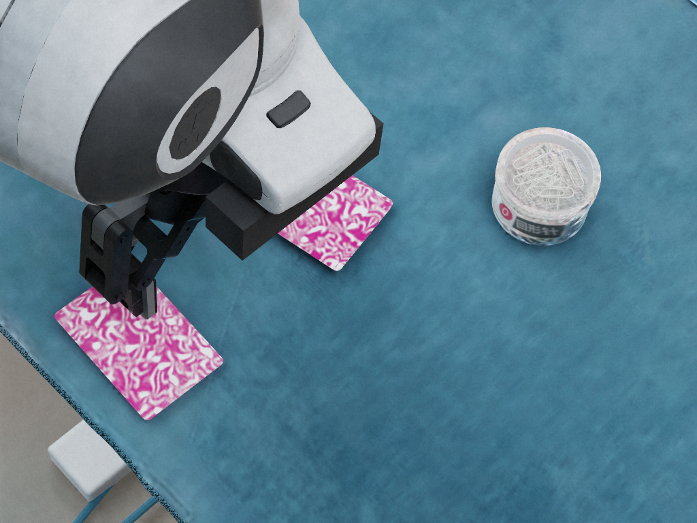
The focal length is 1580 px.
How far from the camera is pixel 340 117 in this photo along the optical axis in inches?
27.93

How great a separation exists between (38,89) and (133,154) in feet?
0.139

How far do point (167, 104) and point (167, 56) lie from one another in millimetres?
17

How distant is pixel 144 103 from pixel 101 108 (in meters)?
0.016

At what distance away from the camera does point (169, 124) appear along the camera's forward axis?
58.8 centimetres

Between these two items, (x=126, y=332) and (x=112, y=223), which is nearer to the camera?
(x=112, y=223)

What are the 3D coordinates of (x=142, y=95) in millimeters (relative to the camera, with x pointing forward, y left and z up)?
(577, 75, 61)

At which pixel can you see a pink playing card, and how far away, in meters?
(158, 356), 0.897 meters

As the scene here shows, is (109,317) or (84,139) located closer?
(84,139)

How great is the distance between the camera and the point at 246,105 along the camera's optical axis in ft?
2.290

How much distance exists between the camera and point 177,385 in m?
0.889

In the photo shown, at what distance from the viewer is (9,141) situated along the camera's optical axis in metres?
0.595

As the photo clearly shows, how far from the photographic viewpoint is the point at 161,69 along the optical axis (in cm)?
58.0

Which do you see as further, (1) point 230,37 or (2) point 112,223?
(2) point 112,223

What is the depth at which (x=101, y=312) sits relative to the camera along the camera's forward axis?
0.909 m

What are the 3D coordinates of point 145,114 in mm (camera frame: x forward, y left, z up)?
(580, 75, 54)

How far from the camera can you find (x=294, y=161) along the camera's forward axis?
0.696 metres

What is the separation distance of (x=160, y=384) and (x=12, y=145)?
12.42 inches
